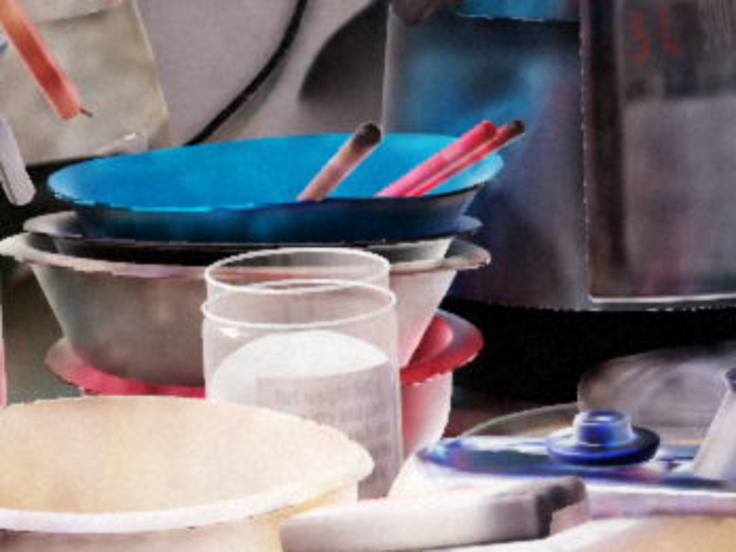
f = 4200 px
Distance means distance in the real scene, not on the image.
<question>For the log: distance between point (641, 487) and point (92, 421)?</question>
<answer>roughly 0.8 feet</answer>
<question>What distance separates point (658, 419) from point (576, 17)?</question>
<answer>roughly 0.7 feet</answer>
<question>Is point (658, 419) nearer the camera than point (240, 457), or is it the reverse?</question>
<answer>point (240, 457)</answer>
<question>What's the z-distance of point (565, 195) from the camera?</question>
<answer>roughly 6.7 feet</answer>
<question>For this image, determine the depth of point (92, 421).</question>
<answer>roughly 5.8 feet</answer>
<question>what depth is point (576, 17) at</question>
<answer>roughly 6.6 feet</answer>
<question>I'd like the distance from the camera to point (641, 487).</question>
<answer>roughly 5.6 feet</answer>
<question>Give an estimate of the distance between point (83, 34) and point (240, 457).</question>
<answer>roughly 1.4 feet</answer>
